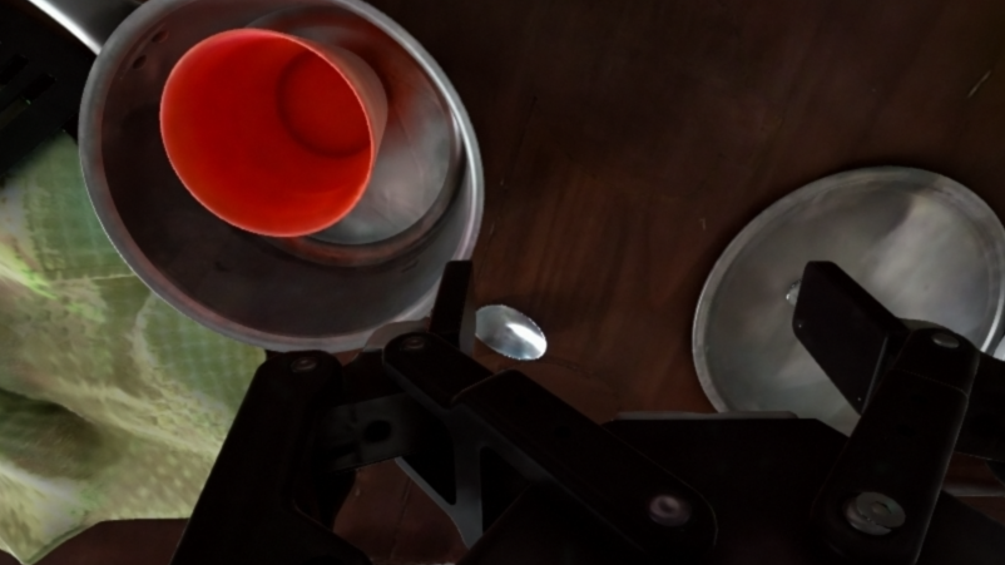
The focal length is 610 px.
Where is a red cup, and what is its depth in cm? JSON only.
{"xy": [237, 108], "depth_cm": 26.6}
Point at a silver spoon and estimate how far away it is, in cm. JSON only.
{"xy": [498, 318], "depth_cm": 36.0}
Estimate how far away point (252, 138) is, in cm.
27.6
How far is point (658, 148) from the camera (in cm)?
32.7
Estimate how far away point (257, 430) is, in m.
0.091
